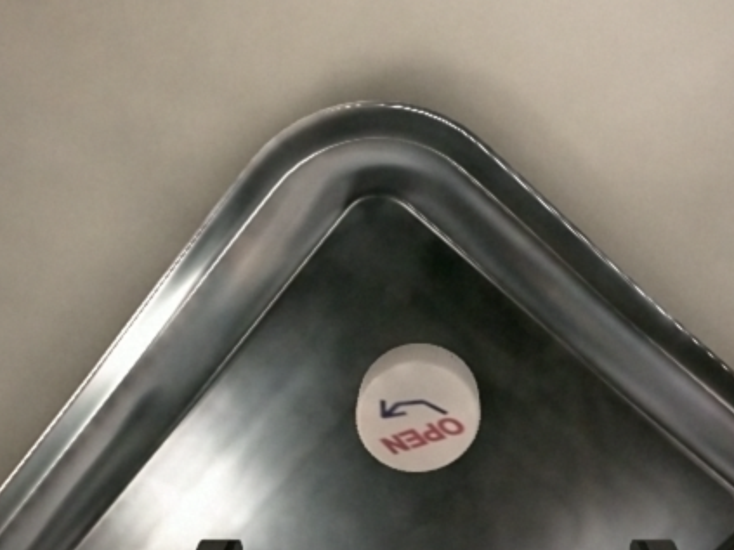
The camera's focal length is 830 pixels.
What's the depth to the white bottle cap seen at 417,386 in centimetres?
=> 20.7
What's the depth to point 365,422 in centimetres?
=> 21.1
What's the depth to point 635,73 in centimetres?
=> 19.8
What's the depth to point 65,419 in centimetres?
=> 20.8
